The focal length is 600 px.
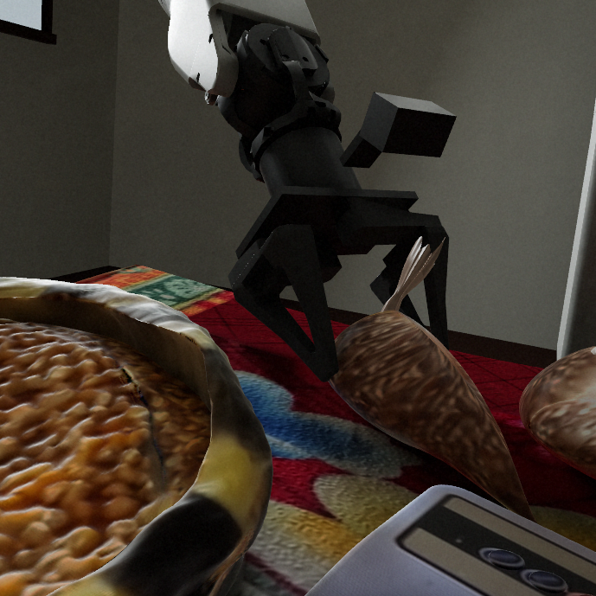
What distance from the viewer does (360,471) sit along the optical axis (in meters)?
0.30

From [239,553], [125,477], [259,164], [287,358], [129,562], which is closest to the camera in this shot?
[129,562]

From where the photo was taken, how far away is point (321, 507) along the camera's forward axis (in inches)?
10.45

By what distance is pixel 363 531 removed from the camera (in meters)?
0.25

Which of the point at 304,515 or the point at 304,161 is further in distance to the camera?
the point at 304,161

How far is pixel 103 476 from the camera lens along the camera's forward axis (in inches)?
8.44

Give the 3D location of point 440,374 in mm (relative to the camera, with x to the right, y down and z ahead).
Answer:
(69, 36, 289)

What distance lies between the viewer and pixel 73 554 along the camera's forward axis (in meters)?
0.18

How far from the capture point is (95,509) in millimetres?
203

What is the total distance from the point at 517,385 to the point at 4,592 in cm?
34.3

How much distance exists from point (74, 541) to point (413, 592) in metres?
0.10

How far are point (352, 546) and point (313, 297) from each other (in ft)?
0.38

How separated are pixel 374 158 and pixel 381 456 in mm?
166

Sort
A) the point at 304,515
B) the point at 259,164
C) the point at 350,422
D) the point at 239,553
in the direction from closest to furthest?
the point at 239,553
the point at 304,515
the point at 350,422
the point at 259,164

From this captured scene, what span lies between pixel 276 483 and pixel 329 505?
0.084ft

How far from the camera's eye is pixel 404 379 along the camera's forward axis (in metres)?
0.29

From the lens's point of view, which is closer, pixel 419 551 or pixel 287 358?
pixel 419 551

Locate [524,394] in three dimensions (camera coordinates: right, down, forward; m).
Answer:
(0.120, 0.051, 0.314)

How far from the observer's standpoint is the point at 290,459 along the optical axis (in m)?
0.30

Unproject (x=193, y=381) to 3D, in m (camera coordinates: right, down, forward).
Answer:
(-0.044, 0.035, 0.266)

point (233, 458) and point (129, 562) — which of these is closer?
point (129, 562)

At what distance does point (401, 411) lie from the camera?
11.15 inches
